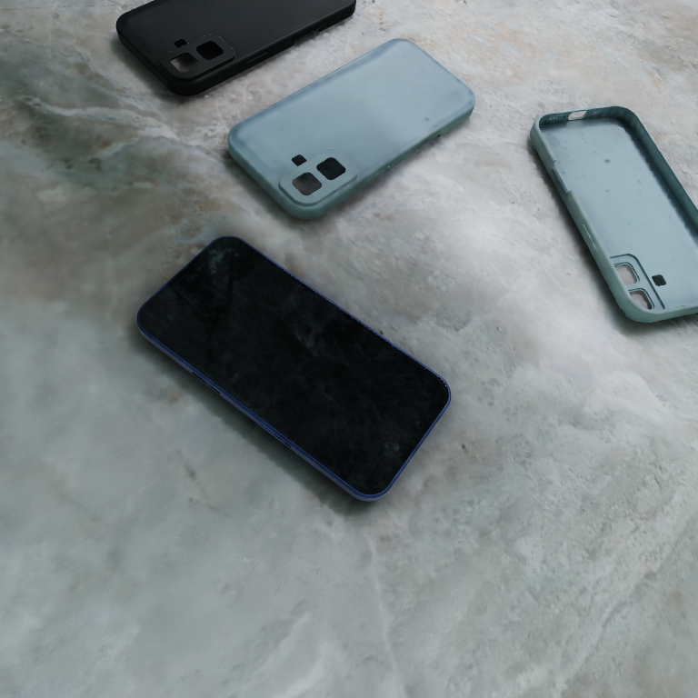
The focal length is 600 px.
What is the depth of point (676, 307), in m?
0.320
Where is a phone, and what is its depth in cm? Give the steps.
Pixel: (362, 408)
Edges: (173, 276), (417, 450)
Size in pixels = sqrt((417 - 173)^2 + (450 - 276)^2) = 300 px
True size: about 14.6 cm
Distance = focal length * true size / size in pixels = 600 * 14.6 / 300 = 29.2 cm
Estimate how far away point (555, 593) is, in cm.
26.4
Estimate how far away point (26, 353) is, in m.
0.283
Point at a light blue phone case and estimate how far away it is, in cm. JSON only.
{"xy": [607, 176], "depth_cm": 37.1}
